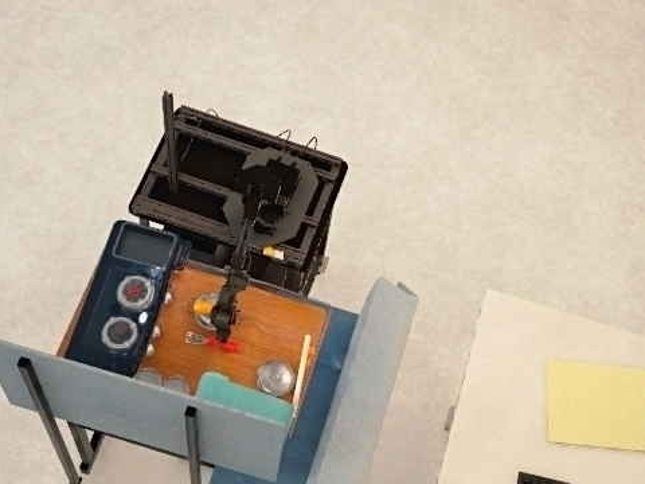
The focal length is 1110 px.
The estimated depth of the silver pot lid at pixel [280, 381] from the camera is 2.67 metres.
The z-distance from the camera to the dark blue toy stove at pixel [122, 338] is 2.66 metres.
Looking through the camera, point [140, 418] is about 2.54 metres away.
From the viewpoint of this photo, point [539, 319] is 2.78 metres away.
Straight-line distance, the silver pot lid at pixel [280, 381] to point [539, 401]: 0.63 metres.
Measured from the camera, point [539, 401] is 2.68 metres away.
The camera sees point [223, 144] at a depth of 2.97 metres.
